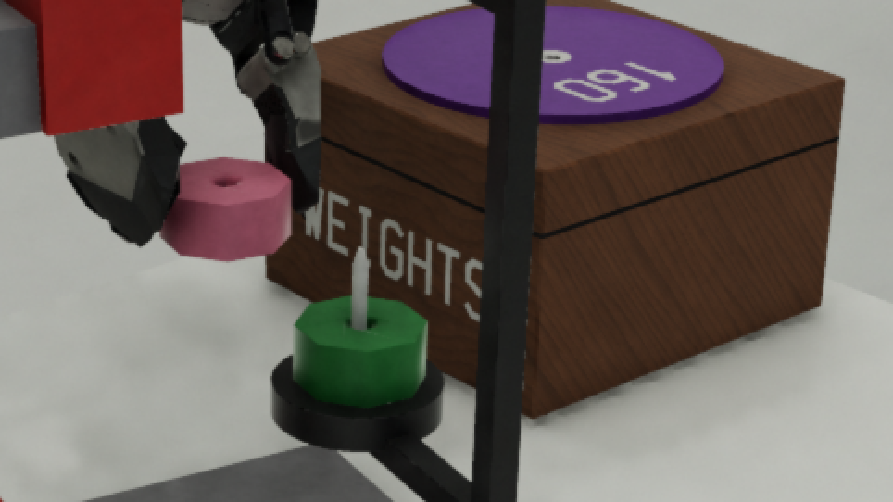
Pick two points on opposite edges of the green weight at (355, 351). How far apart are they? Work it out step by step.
Physical size ≈ 4.2 cm
Edge pixels: (292, 351), (425, 351)
Size in the image = 425 − 292 = 133 px
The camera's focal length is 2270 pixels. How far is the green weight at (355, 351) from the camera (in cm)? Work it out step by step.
Distance from the camera = focal length × physical size / size in the image = 2270 × 4.2 / 133 = 71.7 cm
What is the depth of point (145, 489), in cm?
80.7
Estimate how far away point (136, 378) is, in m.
0.910
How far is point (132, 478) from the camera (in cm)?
83.6
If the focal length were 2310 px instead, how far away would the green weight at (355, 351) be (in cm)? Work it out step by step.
Distance from the camera = focal length × physical size / size in the image = 2310 × 4.2 / 133 = 72.9 cm
